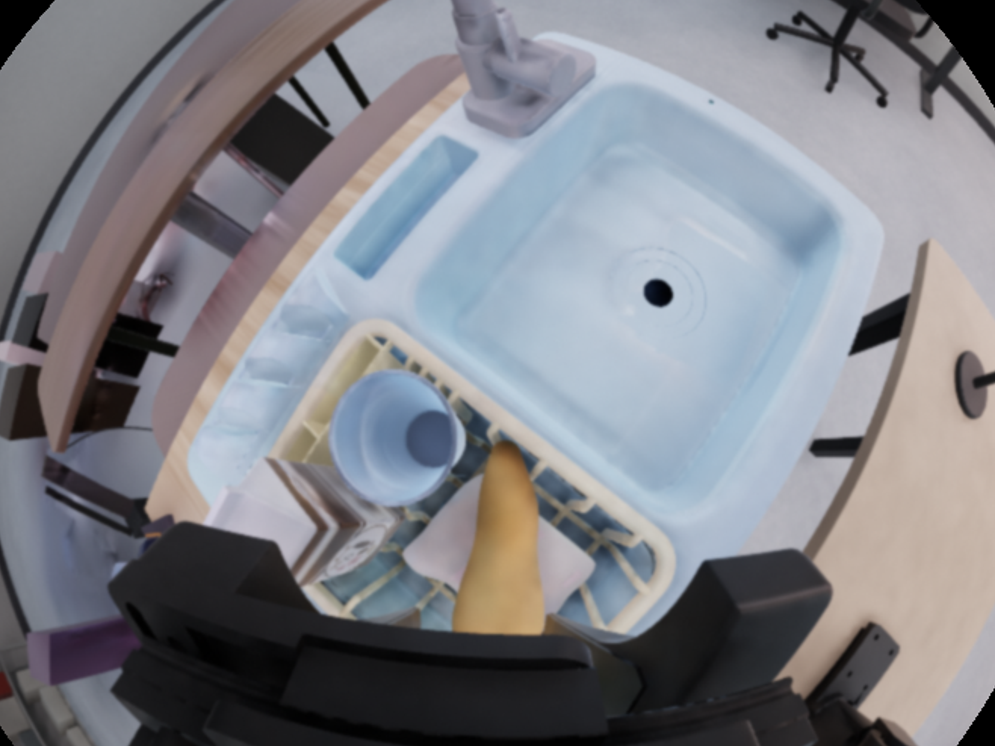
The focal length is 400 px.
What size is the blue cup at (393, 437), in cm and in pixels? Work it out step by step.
Actual size ≈ 4.8 cm
Edge pixels: (346, 485), (439, 392)
Size in pixels = √((439 - 346)² + (485 - 392)²) = 132 px
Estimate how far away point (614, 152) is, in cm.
23.6
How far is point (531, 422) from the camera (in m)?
0.17
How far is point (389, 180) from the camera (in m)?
0.20
